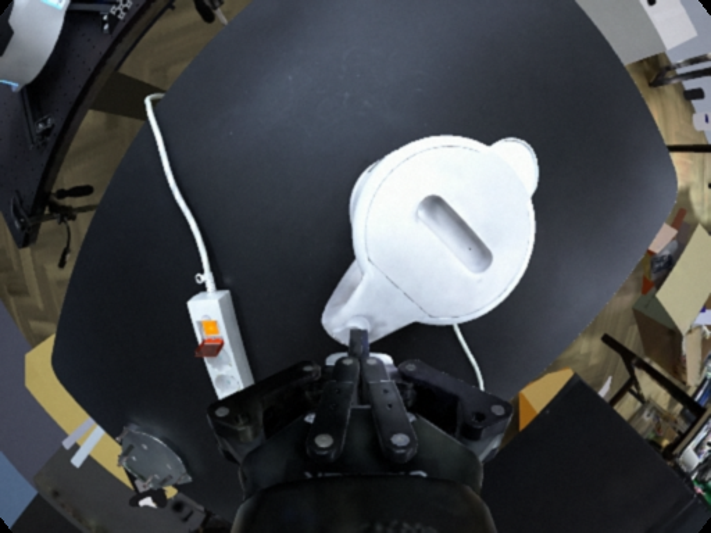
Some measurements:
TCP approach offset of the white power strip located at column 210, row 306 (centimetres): 14.3
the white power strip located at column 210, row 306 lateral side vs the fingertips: left
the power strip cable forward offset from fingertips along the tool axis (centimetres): 16.6
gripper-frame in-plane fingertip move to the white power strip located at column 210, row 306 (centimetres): 18.0 left, 3.4 down
